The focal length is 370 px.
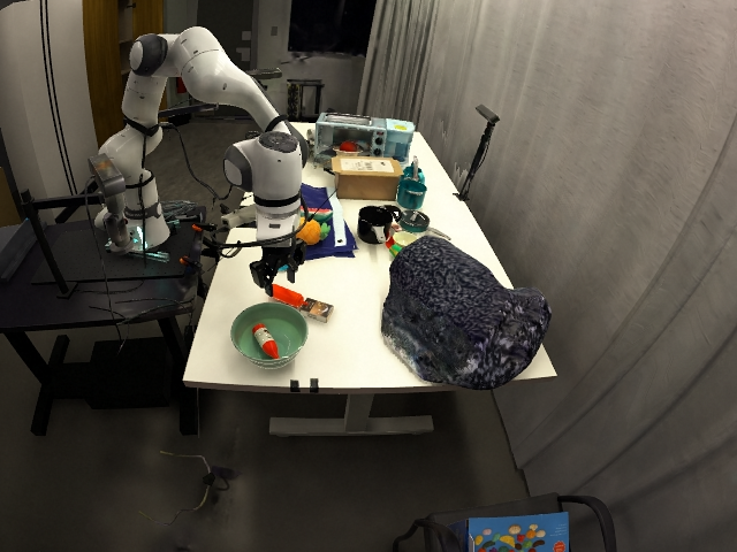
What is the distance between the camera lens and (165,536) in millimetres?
976

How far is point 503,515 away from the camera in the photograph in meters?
0.830

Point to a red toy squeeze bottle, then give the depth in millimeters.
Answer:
[285,297], 915 millimeters

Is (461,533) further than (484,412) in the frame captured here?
No

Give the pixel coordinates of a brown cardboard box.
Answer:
[386, 179]

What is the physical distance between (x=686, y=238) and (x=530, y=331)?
484 mm

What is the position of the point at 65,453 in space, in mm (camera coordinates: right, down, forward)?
(-1333, 782, 1091)

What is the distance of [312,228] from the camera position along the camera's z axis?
1078 mm

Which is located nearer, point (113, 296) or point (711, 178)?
point (711, 178)

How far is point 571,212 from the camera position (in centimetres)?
114.6

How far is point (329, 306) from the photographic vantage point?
92.3cm

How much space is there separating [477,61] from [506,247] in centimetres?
113.8

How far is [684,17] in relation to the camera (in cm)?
52.4

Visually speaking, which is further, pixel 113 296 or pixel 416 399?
pixel 416 399

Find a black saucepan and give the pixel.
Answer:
[367, 227]

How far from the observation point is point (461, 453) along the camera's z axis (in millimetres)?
1431

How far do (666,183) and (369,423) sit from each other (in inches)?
52.46

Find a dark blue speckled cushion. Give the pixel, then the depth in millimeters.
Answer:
[489, 337], 764 millimeters

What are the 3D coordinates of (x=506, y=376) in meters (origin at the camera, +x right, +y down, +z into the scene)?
(0.312, 0.229, 0.774)

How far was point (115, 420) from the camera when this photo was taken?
128.9 cm

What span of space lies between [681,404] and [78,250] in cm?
193.0
